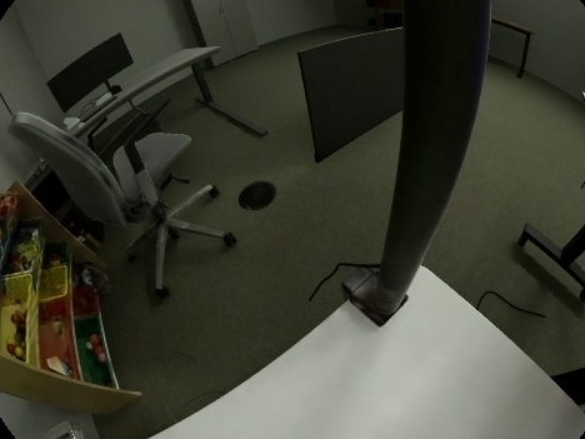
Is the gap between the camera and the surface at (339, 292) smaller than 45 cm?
No.
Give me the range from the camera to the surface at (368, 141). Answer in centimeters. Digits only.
141.8
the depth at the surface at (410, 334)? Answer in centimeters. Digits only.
21.4
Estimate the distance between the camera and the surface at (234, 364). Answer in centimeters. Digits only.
78.9
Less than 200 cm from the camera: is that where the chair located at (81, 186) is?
Yes.
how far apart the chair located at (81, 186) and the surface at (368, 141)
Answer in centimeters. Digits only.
150.9
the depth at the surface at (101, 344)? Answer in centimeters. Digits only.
77.9
